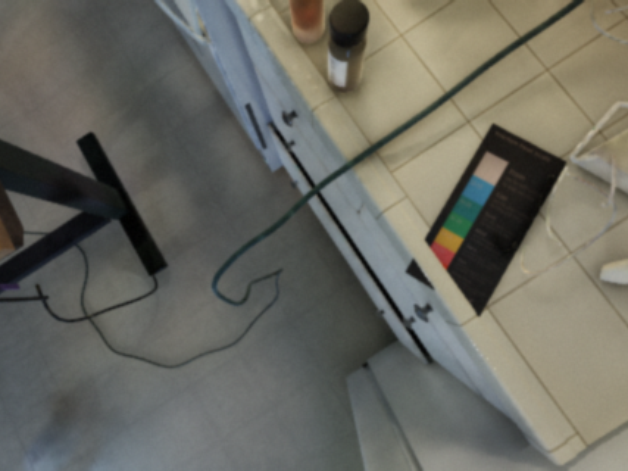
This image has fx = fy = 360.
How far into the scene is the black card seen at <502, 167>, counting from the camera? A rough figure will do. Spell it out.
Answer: Forty-four centimetres.
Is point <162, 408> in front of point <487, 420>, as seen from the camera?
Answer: No.
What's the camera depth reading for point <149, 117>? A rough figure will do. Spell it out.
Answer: One hundred forty-five centimetres.
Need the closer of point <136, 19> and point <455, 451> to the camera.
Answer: Point <455, 451>.
